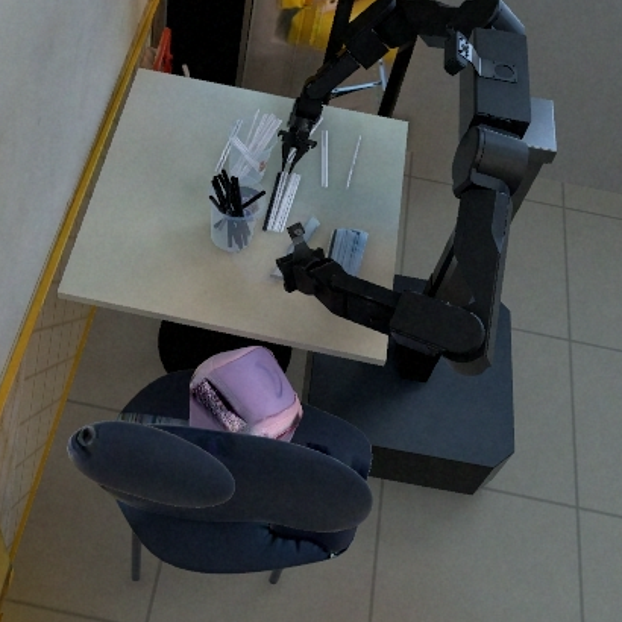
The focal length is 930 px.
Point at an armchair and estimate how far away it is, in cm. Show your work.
Position in the image: (282, 501)
Opposite edges: (80, 473), (366, 479)
Size in the image = sqrt((366 - 80)^2 + (479 - 473)^2) = 286 px
True size ≈ 59.5 cm
Depth = focal length * true size / size in the image = 930 * 59.5 / 286 = 193.5 cm
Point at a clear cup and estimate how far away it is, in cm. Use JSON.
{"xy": [231, 234], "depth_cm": 225.2}
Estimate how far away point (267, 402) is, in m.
2.057
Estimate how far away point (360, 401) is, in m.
2.689
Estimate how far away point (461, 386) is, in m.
2.755
